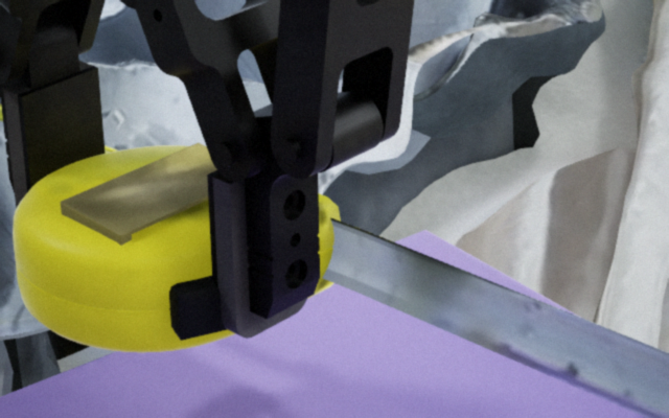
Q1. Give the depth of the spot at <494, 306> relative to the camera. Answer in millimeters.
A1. 389

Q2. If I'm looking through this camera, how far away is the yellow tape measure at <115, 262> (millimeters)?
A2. 390

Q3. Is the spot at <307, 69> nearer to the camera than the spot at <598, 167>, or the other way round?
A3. spot at <307, 69>

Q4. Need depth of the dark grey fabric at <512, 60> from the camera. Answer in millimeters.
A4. 589

